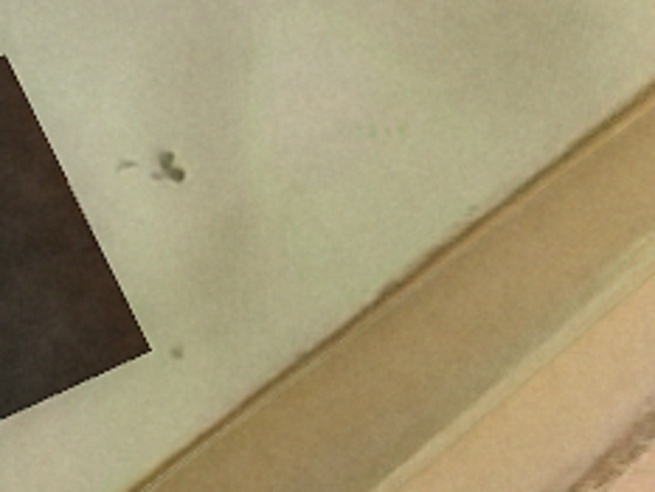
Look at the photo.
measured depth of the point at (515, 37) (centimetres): 30.0
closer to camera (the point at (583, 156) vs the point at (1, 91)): point at (1, 91)
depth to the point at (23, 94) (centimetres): 24.3
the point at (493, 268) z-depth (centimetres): 27.7
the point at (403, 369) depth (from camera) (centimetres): 25.3
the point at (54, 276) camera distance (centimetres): 24.4
